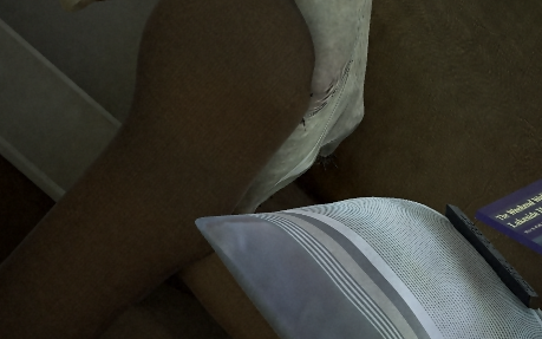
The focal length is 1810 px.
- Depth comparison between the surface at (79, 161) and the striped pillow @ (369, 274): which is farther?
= surface at (79, 161)
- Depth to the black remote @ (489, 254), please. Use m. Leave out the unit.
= 2.40
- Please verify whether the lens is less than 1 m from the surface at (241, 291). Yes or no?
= no
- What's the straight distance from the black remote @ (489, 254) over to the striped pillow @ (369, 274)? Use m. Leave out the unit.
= 0.33
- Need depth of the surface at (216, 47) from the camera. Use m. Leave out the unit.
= 2.14
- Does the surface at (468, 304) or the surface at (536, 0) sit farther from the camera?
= surface at (536, 0)
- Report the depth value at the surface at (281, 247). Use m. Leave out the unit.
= 2.09
